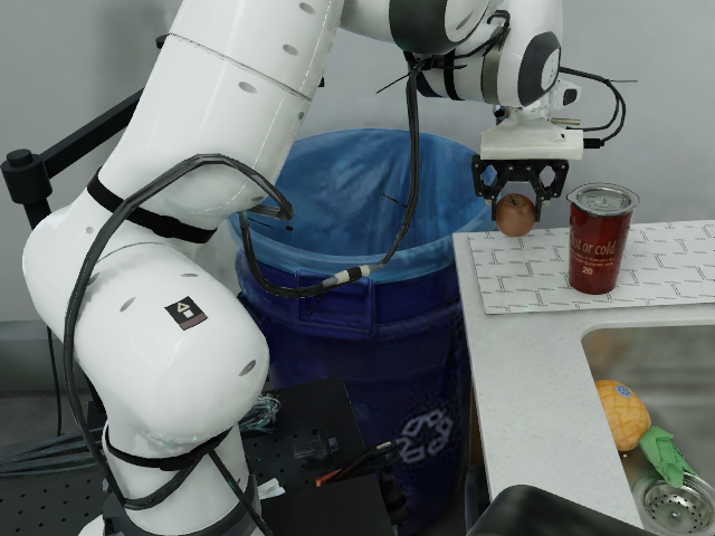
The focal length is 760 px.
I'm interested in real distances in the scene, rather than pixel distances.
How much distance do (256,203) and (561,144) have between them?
1.847ft

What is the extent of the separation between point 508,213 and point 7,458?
0.768 m

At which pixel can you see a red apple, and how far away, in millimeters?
(512, 206), 1150 millimeters

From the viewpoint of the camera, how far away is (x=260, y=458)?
3.066 ft

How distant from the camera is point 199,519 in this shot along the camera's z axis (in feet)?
2.064

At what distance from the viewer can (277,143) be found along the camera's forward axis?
0.526 m

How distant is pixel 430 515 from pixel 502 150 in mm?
1096

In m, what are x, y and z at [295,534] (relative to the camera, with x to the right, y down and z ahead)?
(-0.064, 0.276, 0.790)

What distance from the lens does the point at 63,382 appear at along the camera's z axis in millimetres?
2212

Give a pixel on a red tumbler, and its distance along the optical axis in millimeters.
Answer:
[589, 252], 1066 millimeters

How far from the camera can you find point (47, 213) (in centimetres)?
85.3

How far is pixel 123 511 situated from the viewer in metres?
0.655

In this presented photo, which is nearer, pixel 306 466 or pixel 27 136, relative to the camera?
pixel 306 466

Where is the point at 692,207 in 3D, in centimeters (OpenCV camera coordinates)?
(63.8, -11.6, 145.2)

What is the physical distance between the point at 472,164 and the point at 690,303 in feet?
1.206

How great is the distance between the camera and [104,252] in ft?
1.762

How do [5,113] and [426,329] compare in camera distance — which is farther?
[5,113]

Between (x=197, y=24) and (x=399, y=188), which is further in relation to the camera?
(x=399, y=188)

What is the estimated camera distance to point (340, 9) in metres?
0.531
